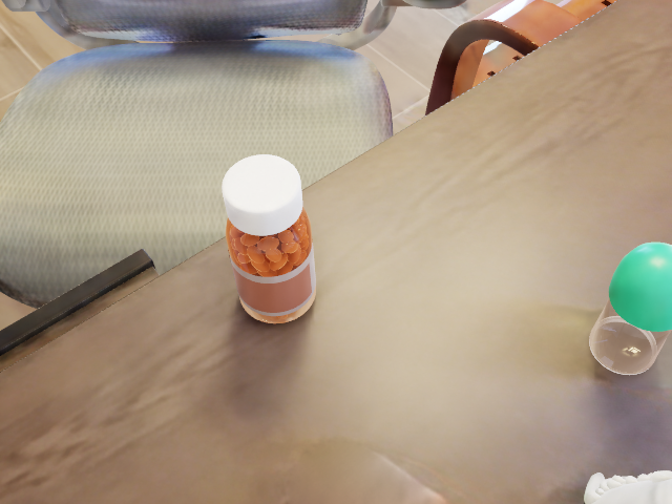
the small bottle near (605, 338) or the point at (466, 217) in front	the small bottle near (605, 338)
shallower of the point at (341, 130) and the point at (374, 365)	the point at (374, 365)
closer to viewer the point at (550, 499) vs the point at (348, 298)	the point at (550, 499)
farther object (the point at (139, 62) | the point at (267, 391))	the point at (139, 62)
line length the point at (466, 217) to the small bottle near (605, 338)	4.8 inches
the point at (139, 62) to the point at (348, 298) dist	29.8 inches
